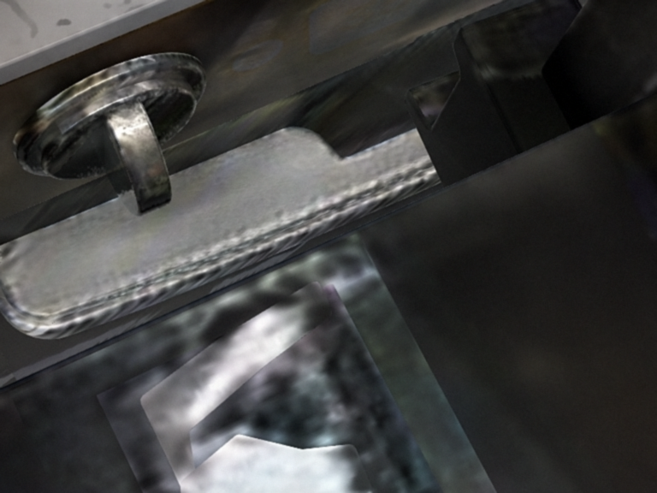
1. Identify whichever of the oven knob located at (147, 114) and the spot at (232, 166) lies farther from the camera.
spot at (232, 166)
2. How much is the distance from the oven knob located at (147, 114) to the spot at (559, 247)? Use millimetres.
214
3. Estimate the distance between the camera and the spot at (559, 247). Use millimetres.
177
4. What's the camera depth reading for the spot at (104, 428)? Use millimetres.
163
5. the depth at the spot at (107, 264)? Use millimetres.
449
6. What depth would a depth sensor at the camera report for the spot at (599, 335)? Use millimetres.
174
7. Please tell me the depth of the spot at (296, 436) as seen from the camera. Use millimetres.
165
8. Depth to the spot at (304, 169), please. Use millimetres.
465
